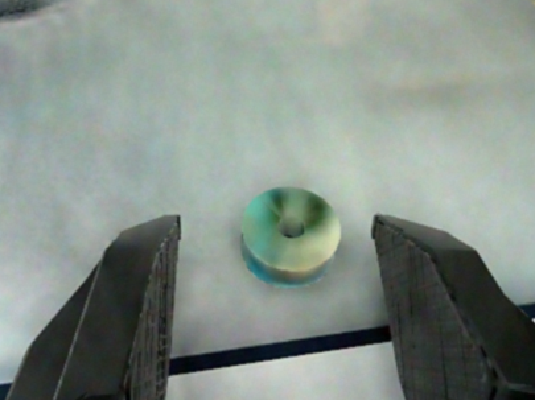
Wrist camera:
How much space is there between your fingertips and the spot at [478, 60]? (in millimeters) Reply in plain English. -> Approximately 94mm.
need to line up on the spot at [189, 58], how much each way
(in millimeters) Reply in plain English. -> The move is 23mm left and 12mm up.
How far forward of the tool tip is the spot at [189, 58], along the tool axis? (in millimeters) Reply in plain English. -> Approximately 63mm.
